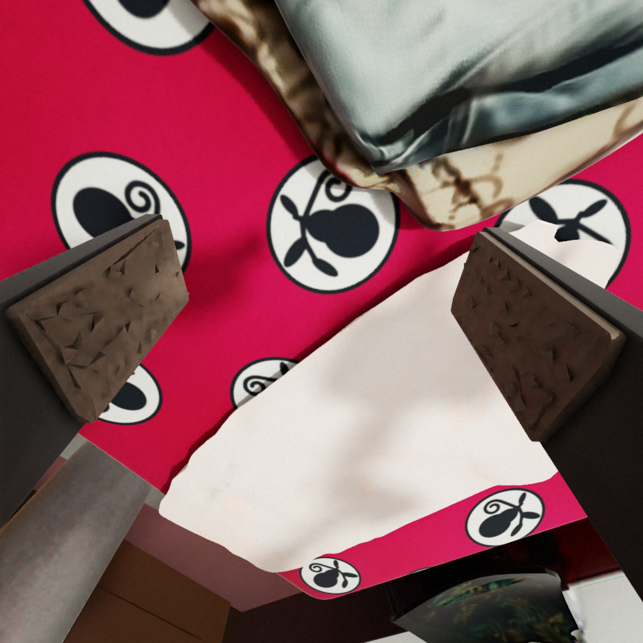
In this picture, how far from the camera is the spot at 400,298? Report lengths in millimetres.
262 millimetres

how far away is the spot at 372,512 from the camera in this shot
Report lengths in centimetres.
38.8 centimetres

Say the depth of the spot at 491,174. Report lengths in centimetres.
18.7 centimetres

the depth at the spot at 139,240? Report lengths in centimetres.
6.4 centimetres

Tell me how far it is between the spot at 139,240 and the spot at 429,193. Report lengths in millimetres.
186 millimetres

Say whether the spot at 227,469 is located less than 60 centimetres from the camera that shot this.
Yes

